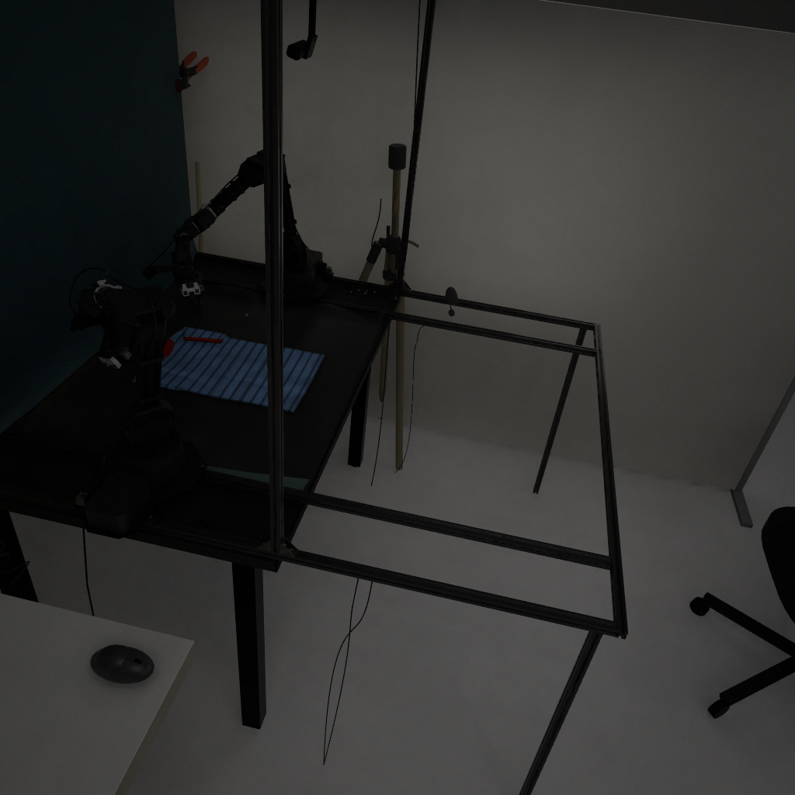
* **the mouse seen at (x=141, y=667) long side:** 4.1 inches
